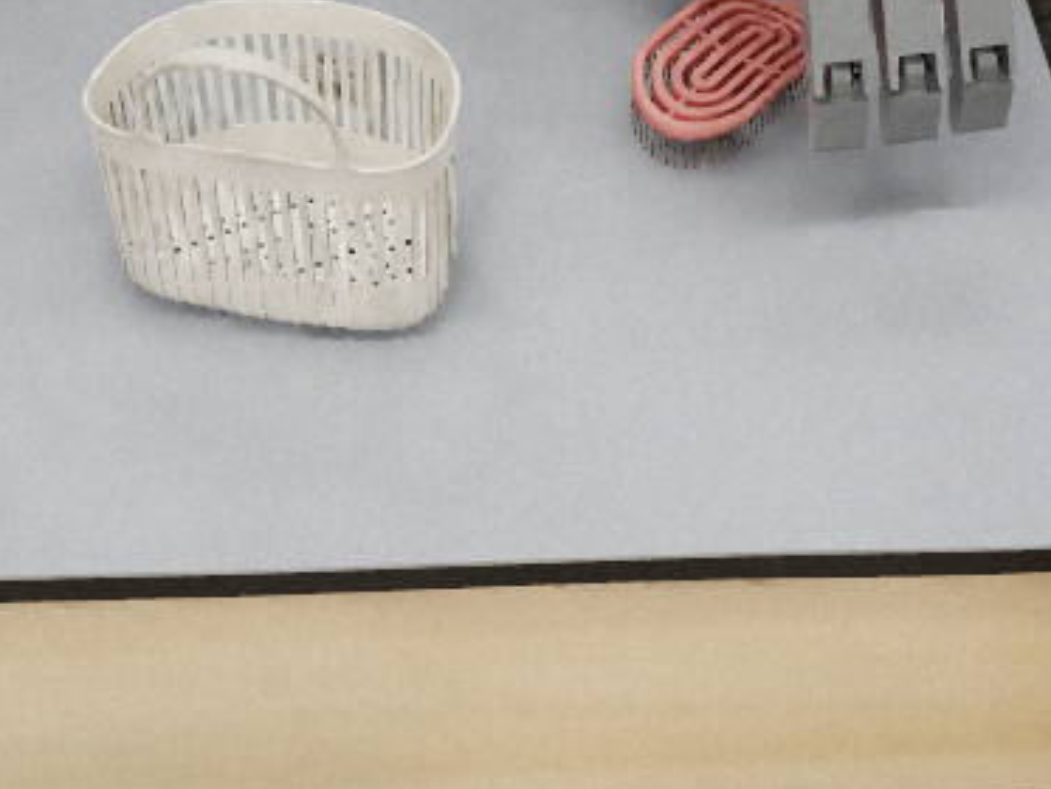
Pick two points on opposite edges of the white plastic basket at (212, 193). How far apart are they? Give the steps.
True span: about 15.2 cm
Edges: (98, 155), (456, 167)
Apparent span = sqrt((456 - 98)^2 + (167 - 155)^2) = 358 px
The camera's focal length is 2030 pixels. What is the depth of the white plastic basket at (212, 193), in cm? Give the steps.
Distance = focal length * true span / apparent span = 2030 * 15.2 / 358 = 86.2 cm
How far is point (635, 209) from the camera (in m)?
0.979
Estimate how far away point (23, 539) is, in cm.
81.4
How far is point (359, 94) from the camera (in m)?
0.949
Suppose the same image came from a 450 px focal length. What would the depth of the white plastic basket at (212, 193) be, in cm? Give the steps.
Distance = focal length * true span / apparent span = 450 * 15.2 / 358 = 19.1 cm
